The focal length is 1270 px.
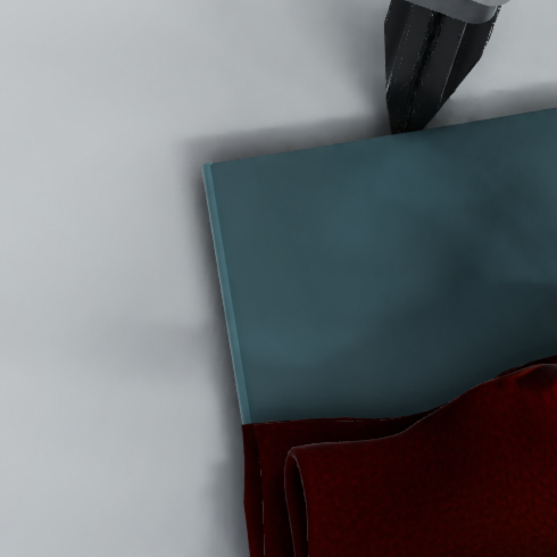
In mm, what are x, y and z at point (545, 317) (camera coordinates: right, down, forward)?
(88, 13, 414)

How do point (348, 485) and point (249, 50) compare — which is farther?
point (249, 50)

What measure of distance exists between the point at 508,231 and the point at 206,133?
0.367 ft

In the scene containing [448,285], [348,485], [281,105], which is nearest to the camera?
[348,485]

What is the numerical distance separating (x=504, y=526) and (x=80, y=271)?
0.557ft

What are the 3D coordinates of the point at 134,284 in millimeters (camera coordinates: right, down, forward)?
(-49, 2, 436)

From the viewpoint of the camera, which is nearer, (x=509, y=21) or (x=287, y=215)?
(x=287, y=215)

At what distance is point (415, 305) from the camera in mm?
417

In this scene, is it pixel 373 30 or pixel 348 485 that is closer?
pixel 348 485

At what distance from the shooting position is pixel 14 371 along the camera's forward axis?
430 millimetres

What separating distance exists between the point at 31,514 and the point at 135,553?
0.037 m

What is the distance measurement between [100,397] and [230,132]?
10.3cm

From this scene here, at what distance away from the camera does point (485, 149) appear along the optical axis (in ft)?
1.412

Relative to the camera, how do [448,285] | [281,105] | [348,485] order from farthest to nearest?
[281,105] > [448,285] > [348,485]

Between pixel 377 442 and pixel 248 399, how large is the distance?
53mm

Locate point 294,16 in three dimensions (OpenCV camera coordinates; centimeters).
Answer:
(0.6, -9.5, 46.0)

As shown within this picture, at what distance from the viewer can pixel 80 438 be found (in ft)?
1.389

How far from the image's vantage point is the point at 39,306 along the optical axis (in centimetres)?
43.6

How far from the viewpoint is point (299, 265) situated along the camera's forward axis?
42.2 centimetres

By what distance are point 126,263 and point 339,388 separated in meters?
0.087

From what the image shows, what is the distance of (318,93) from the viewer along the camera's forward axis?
452 millimetres

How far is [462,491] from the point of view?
0.367m

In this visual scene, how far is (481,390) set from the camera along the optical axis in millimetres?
379
